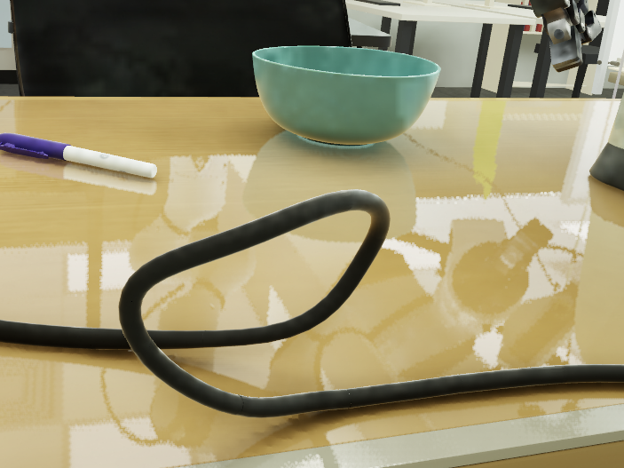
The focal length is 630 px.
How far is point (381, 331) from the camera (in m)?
0.282
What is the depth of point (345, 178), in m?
0.480
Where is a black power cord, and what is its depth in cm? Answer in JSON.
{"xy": [207, 249], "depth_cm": 16.5}
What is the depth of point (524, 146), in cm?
59.9
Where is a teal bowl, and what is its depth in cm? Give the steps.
Location: (395, 96)
Edge pixels: (257, 90), (428, 101)
Apparent size = sqrt((428 - 257)^2 + (101 - 90)^2) = 171 px
Physical size: about 14.8 cm
Distance = focal length * physical size / apparent size = 630 * 14.8 / 171 = 54.5 cm
